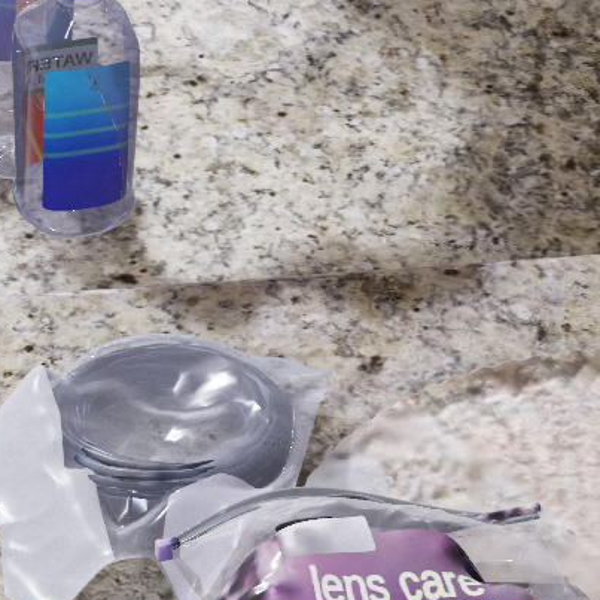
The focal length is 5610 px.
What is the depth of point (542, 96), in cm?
330.1
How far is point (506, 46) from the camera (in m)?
3.341
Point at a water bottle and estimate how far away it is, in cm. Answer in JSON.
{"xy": [85, 185], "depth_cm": 312.5}
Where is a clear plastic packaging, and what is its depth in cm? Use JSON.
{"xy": [179, 402], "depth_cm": 286.1}
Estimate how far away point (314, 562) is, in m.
2.692
